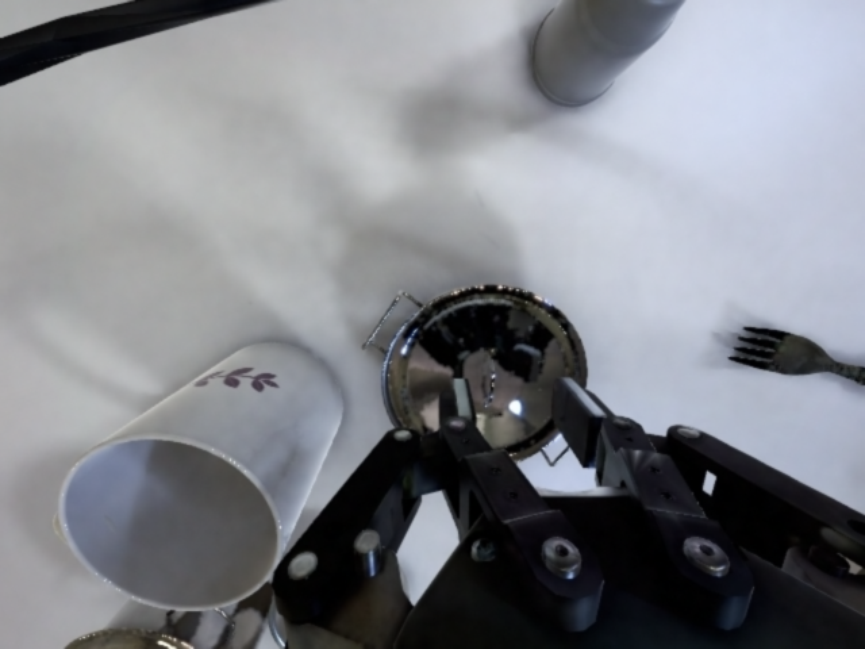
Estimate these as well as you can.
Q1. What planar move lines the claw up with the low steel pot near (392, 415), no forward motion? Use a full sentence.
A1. To line the gripper up with the low steel pot near (392, 415), it should move 5.6 cm to the left and 1.9 cm down.

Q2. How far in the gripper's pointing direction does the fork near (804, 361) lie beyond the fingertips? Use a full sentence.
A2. Projected onto the approach axis, the distance from the fingertips to the fork near (804, 361) comes to 5.2 cm.

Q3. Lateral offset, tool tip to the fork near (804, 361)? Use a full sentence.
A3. Taken left-right from the claw, the fork near (804, 361) is located 19.3 cm to the right.

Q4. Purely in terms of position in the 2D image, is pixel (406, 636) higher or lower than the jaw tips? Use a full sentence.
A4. Pixel (406, 636) is lower in the 2D image.

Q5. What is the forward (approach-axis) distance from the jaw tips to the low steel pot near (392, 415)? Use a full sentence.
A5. Ignoring sideways offset, the low steel pot near (392, 415) is ahead of the fingertips along the gripper's pointing direction by 1.4 cm.

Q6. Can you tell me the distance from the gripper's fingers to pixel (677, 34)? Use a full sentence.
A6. Pixel (677, 34) lies roughly 19.5 cm from the fingertips.

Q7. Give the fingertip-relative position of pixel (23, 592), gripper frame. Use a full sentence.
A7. My fingers reach pixel (23, 592) once I move 34.2 cm to the left, 18.8 cm down and 5.1 cm forward.

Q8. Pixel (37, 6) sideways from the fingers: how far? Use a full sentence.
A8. The left/right displacement of pixel (37, 6) relative to the tool tip is 22.2 cm to the left.

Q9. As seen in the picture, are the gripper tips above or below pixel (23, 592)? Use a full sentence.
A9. The gripper tips appear above pixel (23, 592) in the picture.

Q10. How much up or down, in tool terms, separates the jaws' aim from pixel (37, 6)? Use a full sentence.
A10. The vertical component of pixel (37, 6)'s offset from the gripper axis, in the wrist image, is 17.7 cm up.

